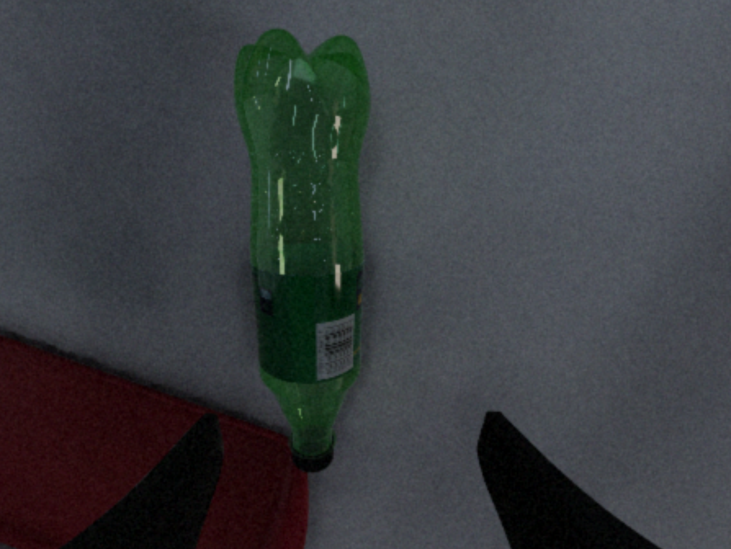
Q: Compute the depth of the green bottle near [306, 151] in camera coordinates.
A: Approx. 15.1 centimetres.
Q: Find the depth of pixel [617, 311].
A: Approx. 22.6 centimetres.
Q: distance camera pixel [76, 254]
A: Approx. 23.4 centimetres.
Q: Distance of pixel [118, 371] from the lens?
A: Approx. 26.2 centimetres.
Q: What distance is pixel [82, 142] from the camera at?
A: Approx. 21.1 centimetres.
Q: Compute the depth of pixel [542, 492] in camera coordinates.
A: Approx. 9.8 centimetres.
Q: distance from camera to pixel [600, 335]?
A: Approx. 23.1 centimetres.
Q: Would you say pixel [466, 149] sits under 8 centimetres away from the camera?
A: No.
